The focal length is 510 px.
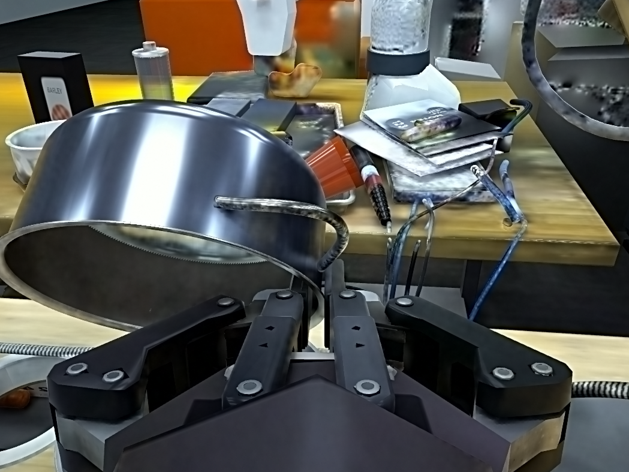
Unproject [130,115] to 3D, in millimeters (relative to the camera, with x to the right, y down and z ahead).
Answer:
(-59, -38, 164)

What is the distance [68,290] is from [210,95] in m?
0.96

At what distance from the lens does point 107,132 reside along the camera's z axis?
16.2cm

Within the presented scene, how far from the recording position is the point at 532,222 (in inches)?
25.85

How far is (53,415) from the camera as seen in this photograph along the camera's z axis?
127 mm

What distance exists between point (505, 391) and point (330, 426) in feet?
0.21

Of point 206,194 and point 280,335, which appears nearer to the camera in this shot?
point 280,335

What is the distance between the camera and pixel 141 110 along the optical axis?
165 mm

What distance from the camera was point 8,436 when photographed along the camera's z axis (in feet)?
3.91

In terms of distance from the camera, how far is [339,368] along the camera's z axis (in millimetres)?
118

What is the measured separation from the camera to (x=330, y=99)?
1177mm

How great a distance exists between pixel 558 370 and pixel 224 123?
0.12 metres

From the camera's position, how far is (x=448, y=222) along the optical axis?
26.11 inches

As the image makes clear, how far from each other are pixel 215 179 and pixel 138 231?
0.371ft

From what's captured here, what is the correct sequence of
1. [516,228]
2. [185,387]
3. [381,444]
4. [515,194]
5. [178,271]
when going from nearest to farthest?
[381,444]
[185,387]
[178,271]
[516,228]
[515,194]

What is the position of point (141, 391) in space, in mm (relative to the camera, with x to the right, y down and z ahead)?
(-42, 37, 124)

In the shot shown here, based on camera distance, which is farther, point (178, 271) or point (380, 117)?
point (380, 117)
